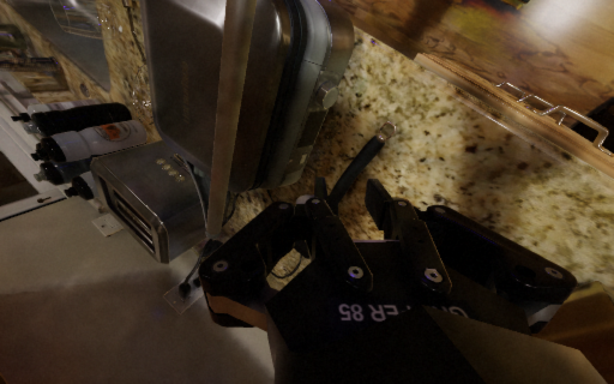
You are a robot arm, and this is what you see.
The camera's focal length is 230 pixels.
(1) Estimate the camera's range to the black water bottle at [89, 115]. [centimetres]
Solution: 62.4
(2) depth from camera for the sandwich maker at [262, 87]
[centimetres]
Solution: 26.0
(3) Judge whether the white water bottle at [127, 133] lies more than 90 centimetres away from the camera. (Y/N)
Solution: N
